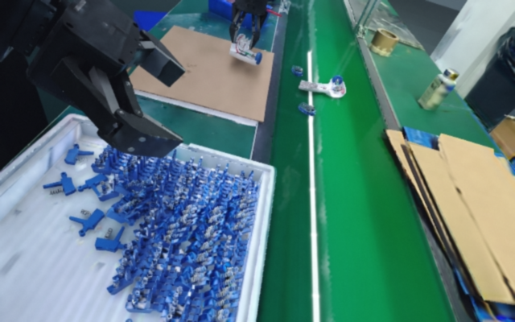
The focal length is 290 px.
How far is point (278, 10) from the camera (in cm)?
123.6
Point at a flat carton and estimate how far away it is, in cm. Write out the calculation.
Position in the image: (431, 203)
Edges: (400, 144), (473, 296)
Span in the image = √((473 − 400)² + (296 − 144)²) = 169 px
Physical span ≈ 35.4 cm
Distance = focal length × physical span ÷ span in the image = 290 × 35.4 ÷ 169 = 60.7 cm
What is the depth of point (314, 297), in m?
0.417
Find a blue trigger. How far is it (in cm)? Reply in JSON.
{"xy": [95, 218], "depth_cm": 37.2}
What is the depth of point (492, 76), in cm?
193.7
